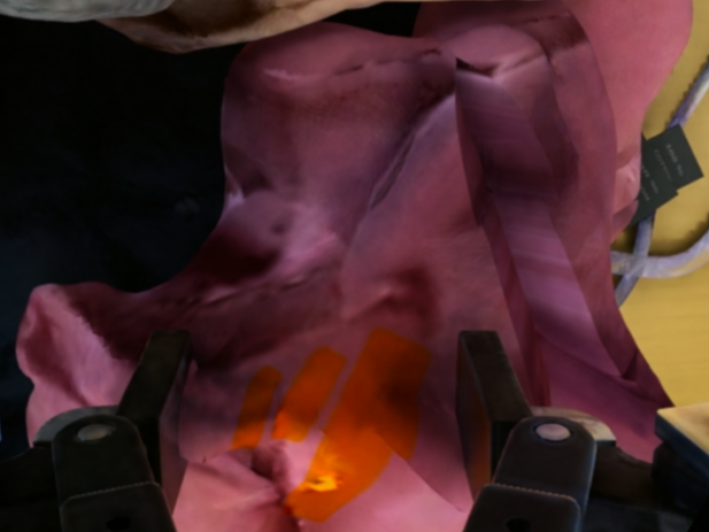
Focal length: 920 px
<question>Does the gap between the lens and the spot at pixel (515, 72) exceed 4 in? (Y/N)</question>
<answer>Y</answer>
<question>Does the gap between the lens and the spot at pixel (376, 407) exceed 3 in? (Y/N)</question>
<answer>Y</answer>
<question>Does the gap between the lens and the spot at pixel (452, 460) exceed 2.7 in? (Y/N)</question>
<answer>Y</answer>
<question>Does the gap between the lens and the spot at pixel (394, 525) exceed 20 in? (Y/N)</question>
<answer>N</answer>
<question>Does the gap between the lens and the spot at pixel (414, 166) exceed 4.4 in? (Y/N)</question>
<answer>Y</answer>
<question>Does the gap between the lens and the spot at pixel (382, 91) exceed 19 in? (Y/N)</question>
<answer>N</answer>
